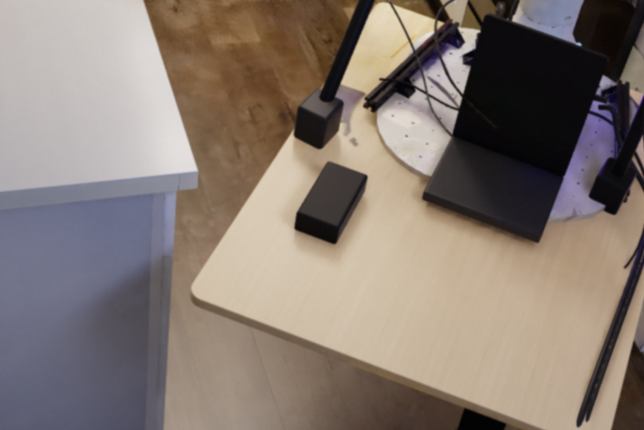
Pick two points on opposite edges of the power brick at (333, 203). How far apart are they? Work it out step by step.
Physical span ≈ 8.2 cm
Edge pixels: (309, 190), (352, 214)
Apparent span = √((352 - 309)² + (214 - 190)²) = 49 px
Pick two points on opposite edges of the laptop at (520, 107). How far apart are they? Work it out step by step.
Physical span ≈ 33.0 cm
Edge pixels: (480, 221), (547, 34)
Apparent span = √((547 - 480)² + (221 - 34)²) = 199 px
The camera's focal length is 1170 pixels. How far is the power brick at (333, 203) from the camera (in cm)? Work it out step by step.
Depth = focal length × physical span / apparent span = 1170 × 8.2 / 49 = 195.8 cm
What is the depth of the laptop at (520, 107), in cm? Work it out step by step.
Depth = focal length × physical span / apparent span = 1170 × 33.0 / 199 = 194.0 cm
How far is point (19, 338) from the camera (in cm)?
201.7
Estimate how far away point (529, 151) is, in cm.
207.9
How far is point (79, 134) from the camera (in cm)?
183.5
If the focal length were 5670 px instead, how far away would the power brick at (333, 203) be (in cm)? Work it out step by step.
Depth = focal length × physical span / apparent span = 5670 × 8.2 / 49 = 948.9 cm
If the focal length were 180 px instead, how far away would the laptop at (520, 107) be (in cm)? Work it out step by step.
Depth = focal length × physical span / apparent span = 180 × 33.0 / 199 = 29.8 cm
